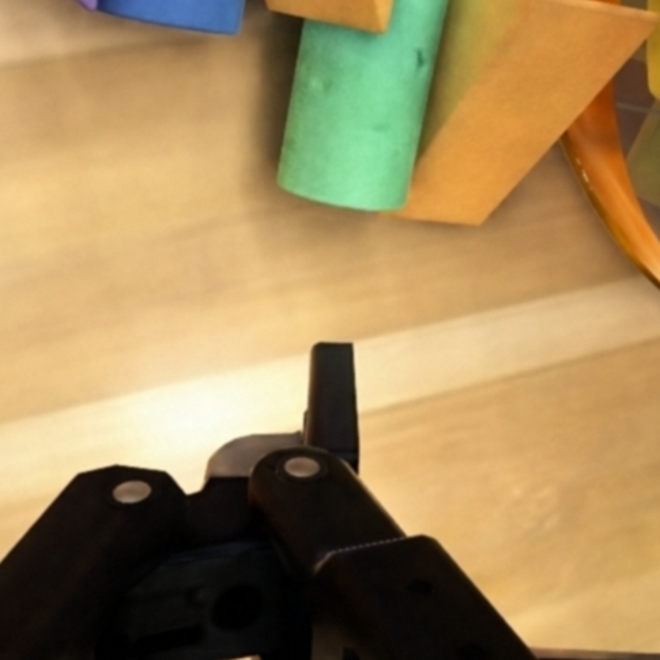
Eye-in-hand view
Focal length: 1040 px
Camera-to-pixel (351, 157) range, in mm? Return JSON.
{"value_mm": 281}
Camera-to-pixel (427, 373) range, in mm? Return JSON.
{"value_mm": 358}
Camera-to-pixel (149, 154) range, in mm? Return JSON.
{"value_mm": 301}
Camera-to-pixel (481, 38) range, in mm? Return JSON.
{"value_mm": 267}
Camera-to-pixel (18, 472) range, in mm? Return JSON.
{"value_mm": 324}
